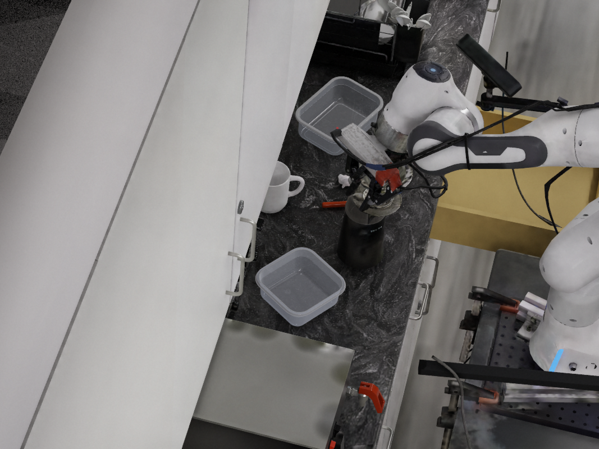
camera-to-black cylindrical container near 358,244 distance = 429 centimeters
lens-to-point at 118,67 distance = 231 centimeters
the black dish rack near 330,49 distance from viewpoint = 477 centimeters
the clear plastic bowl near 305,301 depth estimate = 427 centimeters
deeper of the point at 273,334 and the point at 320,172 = The point at 320,172
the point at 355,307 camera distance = 427 centimeters
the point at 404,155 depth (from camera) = 395 centimeters
